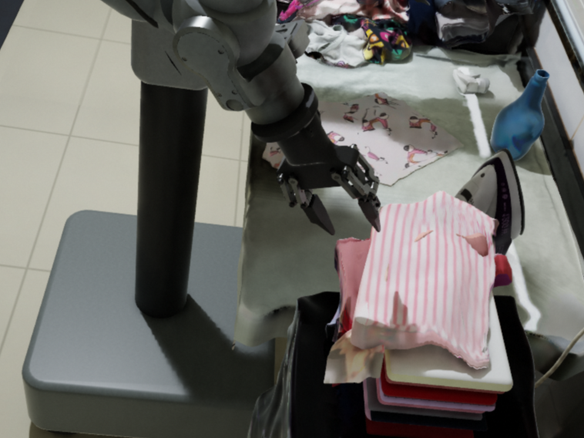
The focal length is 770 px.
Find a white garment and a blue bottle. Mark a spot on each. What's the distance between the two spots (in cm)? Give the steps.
White garment: pixel (324, 48), depth ≈ 170.6 cm
Blue bottle: pixel (512, 128), depth ≈ 152.6 cm
Difference across the image ≈ 41.1 cm
Depth difference = 170.6 - 152.6 = 18.0 cm
Distance = √(difference across the image² + depth difference²) = √(41.1² + 18.0²) = 44.9 cm
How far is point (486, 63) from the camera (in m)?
1.800
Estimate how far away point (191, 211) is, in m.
1.685
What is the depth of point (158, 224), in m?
1.667
